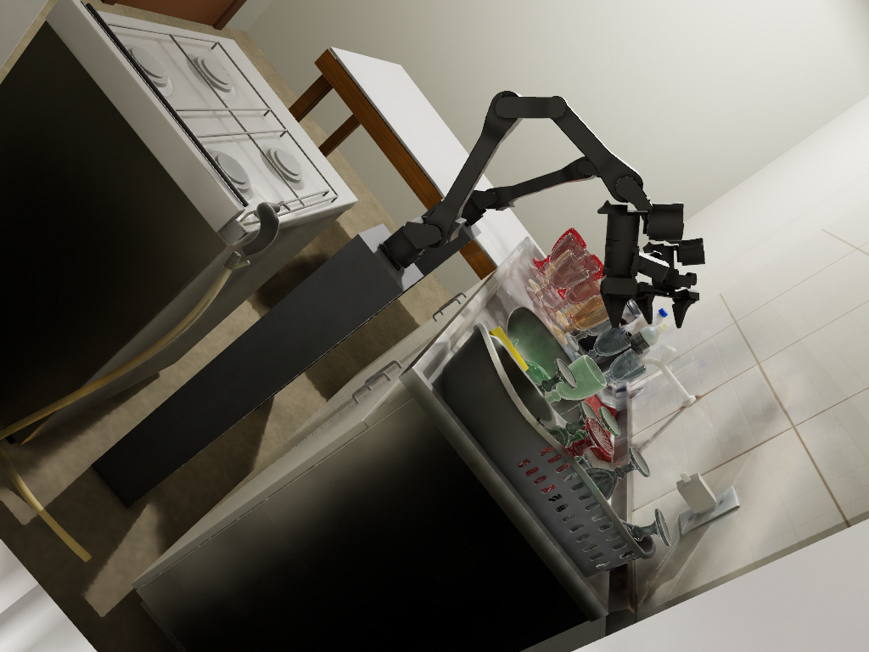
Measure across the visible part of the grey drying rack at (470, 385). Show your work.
Physical span ≈ 45.0 cm
Edge pixels: (457, 350), (621, 564)
Span in pixels = √((621 − 457)² + (564 − 350)²) = 270 px
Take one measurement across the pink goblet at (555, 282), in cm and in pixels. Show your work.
Physical span ≈ 18.4 cm
Edge pixels: (532, 300), (581, 264)
Span in pixels = √((581 − 532)² + (300 − 264)²) = 61 px
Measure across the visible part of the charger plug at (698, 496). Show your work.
Physical span ≈ 8.5 cm
Edge pixels: (682, 473), (708, 510)
Span in pixels = √((708 − 682)² + (510 − 473)²) = 45 px
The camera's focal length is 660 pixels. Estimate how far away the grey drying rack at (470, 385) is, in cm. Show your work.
Distance = focal length × physical span ÷ span in pixels = 660 × 45.0 ÷ 270 = 110.0 cm
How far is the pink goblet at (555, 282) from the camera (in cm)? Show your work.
Distance = focal length × physical span ÷ span in pixels = 660 × 18.4 ÷ 61 = 199.1 cm
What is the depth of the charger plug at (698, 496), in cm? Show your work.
Distance = focal length × physical span ÷ span in pixels = 660 × 8.5 ÷ 45 = 124.7 cm
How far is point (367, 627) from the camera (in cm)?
127.9
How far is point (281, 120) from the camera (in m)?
1.58
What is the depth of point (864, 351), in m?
1.30
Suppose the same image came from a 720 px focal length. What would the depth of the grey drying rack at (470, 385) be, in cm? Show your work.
Distance = focal length × physical span ÷ span in pixels = 720 × 45.0 ÷ 270 = 120.0 cm
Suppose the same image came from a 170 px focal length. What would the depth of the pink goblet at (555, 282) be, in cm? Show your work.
Distance = focal length × physical span ÷ span in pixels = 170 × 18.4 ÷ 61 = 51.3 cm
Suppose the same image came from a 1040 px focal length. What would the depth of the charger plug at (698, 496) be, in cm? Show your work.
Distance = focal length × physical span ÷ span in pixels = 1040 × 8.5 ÷ 45 = 196.4 cm
